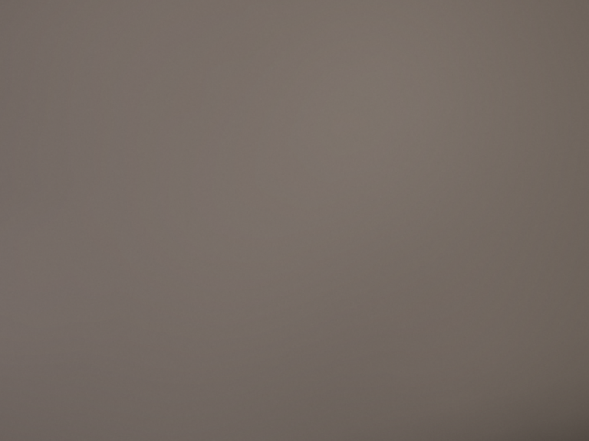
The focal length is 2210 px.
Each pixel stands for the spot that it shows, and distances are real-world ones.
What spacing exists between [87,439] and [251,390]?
3.22 inches

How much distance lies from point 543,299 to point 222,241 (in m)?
0.18

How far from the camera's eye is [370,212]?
1022 millimetres

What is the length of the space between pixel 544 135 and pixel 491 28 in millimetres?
70

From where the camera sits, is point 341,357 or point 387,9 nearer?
point 387,9

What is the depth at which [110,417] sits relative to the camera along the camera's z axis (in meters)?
1.04

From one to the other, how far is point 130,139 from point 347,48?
102 mm

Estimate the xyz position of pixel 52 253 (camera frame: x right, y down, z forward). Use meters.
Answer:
(-0.107, 0.015, 0.979)

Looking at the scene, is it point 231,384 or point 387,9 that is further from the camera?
point 231,384

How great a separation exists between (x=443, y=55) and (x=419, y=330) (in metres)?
0.15

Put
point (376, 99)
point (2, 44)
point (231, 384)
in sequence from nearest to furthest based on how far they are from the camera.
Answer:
point (2, 44) < point (376, 99) < point (231, 384)

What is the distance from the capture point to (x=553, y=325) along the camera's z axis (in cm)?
110.0

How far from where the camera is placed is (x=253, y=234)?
3.305 feet

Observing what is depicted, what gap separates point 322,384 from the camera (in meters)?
1.07

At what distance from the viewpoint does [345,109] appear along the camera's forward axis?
98.4 centimetres

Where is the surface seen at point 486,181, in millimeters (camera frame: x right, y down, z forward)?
(90, -18, 1033)

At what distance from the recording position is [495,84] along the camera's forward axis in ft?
3.29

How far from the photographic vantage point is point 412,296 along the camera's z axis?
105.9 centimetres

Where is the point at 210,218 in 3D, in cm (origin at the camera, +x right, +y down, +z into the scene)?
(-3.8, -0.1, 99.5)

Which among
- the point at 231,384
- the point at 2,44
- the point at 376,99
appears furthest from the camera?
the point at 231,384

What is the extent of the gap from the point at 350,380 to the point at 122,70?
224 millimetres

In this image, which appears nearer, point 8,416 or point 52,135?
point 52,135

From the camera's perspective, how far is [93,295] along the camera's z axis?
3.277 feet
